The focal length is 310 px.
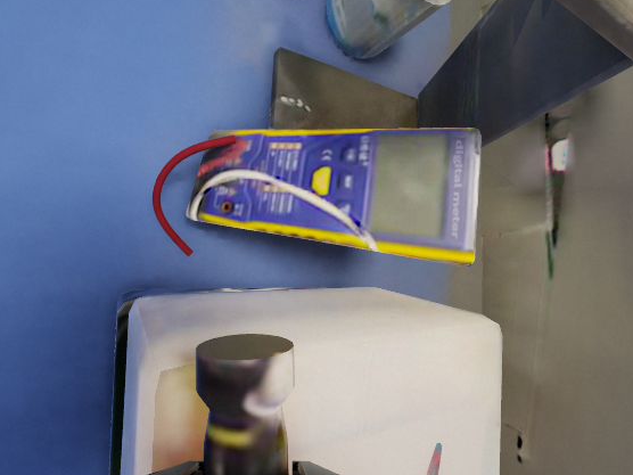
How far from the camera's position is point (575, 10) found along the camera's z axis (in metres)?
0.080

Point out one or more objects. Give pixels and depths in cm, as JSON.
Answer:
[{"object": "wide translucent bottle", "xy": [391, 8], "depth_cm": 21.6}]

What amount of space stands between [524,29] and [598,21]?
9.0 centimetres

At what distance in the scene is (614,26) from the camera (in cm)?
8.6

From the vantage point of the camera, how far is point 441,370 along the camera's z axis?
129mm

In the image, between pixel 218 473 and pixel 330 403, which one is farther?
pixel 330 403

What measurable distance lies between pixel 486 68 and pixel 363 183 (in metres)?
0.103

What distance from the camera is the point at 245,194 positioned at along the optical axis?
0.173m

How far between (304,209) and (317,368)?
0.293ft

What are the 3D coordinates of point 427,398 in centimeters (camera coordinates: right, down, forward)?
(3.8, 5.6, 12.5)

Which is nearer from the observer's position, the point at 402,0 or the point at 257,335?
the point at 257,335

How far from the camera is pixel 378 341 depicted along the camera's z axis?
4.41 inches

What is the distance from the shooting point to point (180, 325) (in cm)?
9.5

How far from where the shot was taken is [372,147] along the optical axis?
163 mm

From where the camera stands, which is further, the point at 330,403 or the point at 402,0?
the point at 402,0

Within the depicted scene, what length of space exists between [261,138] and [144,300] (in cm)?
10.7

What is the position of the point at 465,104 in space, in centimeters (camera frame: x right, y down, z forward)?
(9.3, -8.8, 21.1)

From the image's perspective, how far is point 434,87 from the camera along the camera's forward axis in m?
0.260
